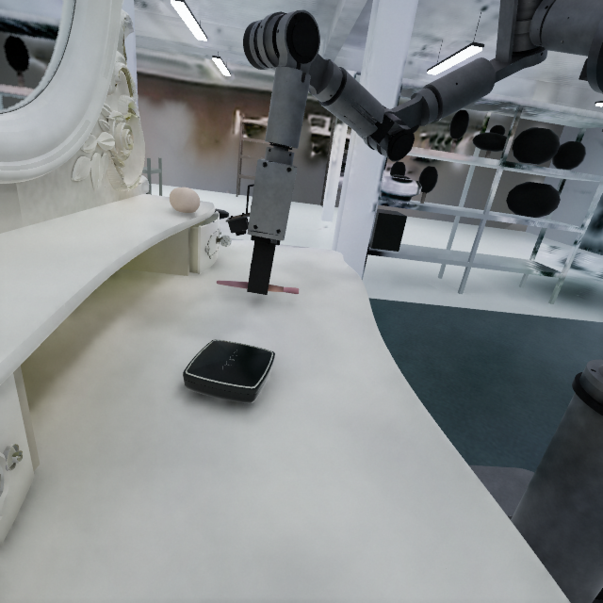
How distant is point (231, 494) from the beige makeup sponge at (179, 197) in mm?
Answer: approx 438 millimeters
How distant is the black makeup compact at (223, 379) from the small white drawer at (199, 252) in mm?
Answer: approx 321 millimeters
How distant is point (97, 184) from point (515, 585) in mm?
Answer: approx 589 millimeters
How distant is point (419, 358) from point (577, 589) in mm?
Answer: approx 1507 millimeters
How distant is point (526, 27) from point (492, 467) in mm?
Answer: approx 910 millimeters
